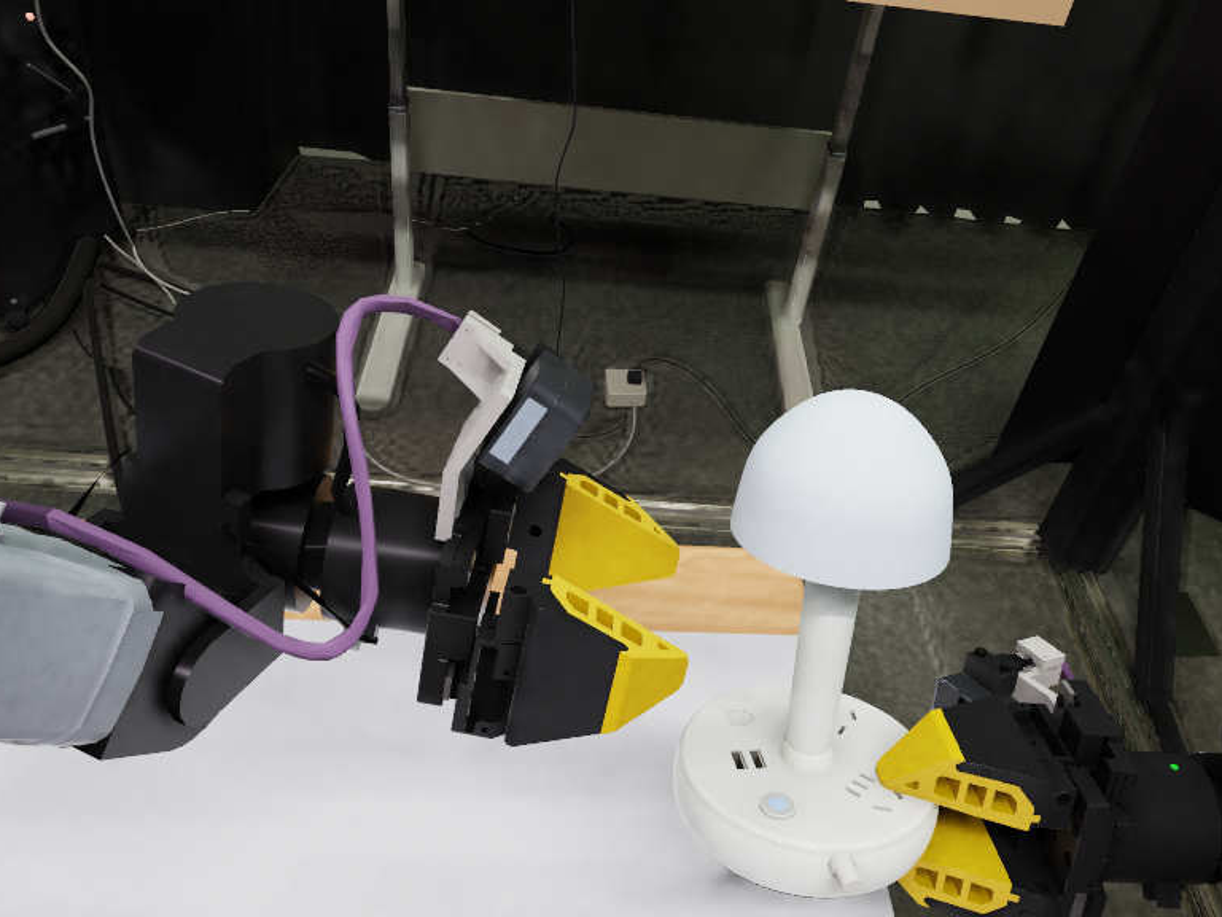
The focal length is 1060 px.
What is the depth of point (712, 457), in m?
1.749
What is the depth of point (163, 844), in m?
0.552
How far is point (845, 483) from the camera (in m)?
0.389
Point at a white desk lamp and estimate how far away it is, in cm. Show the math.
Position in the image: (796, 822)
Endpoints: (800, 896), (825, 393)
Size in the image = √((825 − 800)² + (896 − 393)²) = 504 px
True size ≈ 20.4 cm
Distance from the camera = focal length × true size ÷ size in the image = 1060 × 20.4 ÷ 504 = 42.9 cm
